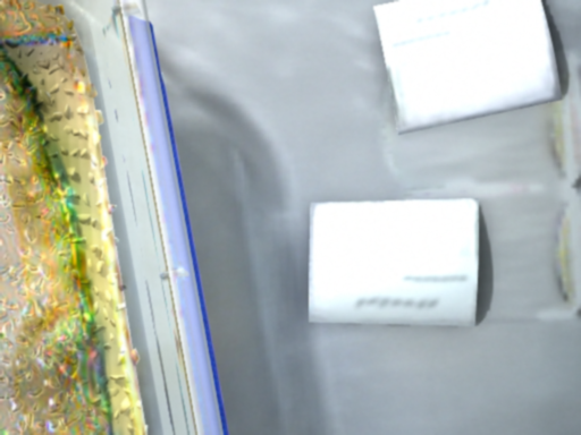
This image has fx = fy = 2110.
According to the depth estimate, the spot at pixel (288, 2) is 100.8 cm from the camera.
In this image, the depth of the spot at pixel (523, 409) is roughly 99.3 cm.
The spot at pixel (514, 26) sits 99.3 cm from the camera.
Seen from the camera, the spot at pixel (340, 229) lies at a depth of 99.2 cm.
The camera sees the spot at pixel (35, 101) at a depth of 96.1 cm.
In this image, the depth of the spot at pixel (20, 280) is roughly 95.0 cm.
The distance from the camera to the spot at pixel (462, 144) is 100.2 cm.
